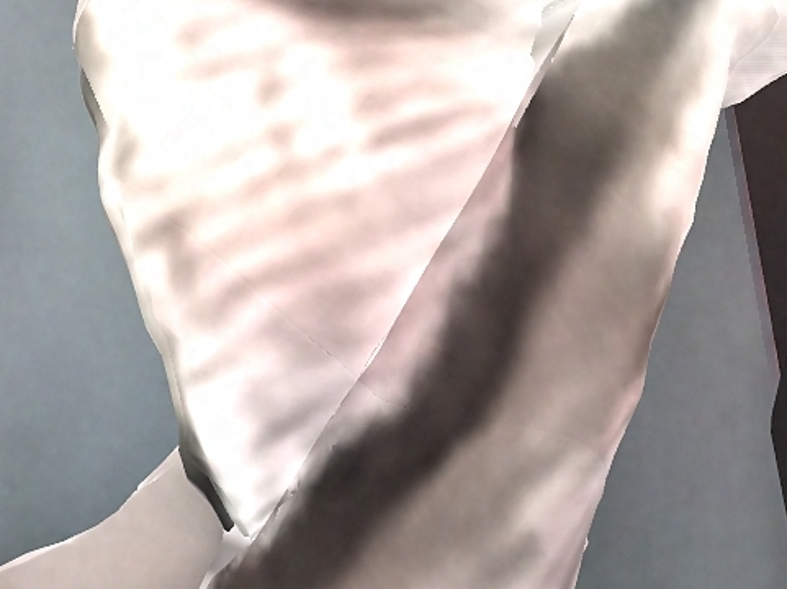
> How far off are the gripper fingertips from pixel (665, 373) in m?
0.049 m
